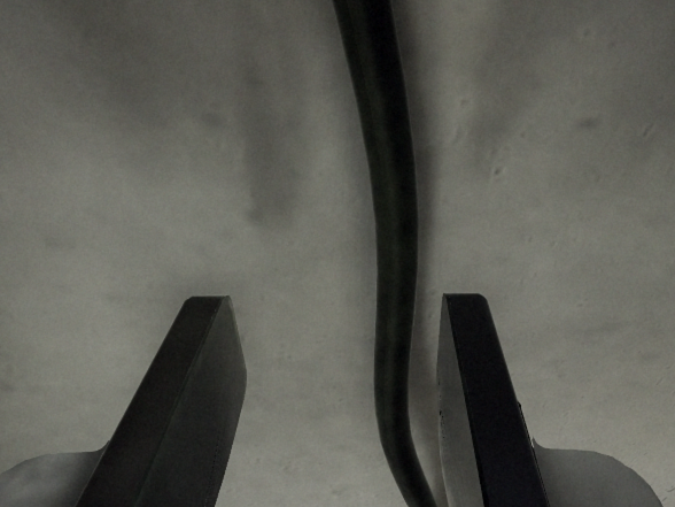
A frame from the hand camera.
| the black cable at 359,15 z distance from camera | 63 mm |
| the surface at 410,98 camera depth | 91 mm |
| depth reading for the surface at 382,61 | 66 mm |
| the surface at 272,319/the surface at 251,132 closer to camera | the surface at 251,132 |
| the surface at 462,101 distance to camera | 94 mm |
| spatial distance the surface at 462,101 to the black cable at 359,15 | 38 mm |
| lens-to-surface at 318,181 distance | 97 mm |
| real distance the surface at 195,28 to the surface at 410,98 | 39 mm |
